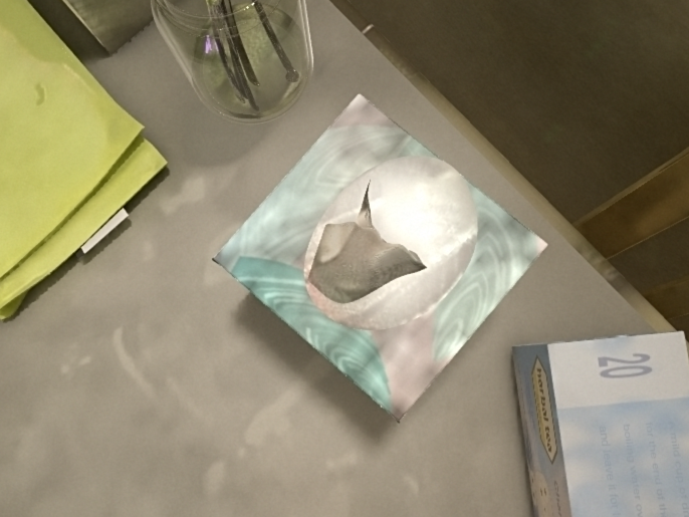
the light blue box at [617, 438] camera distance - 0.342 m.
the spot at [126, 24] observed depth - 0.446 m.
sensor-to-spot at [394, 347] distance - 0.304 m.
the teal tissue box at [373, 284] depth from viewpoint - 0.305 m.
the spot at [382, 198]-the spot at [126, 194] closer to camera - The spot at [382, 198].
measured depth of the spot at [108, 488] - 0.420 m.
